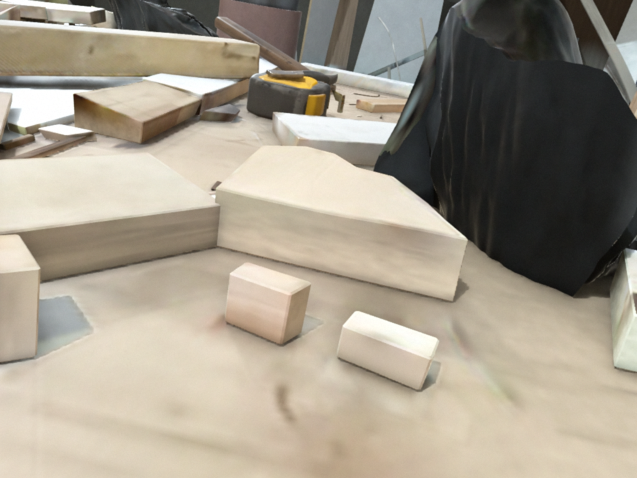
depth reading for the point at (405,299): 27 centimetres.
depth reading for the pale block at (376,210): 28 centimetres.
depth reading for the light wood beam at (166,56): 59 centimetres.
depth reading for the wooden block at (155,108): 46 centimetres.
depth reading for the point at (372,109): 72 centimetres.
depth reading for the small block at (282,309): 21 centimetres.
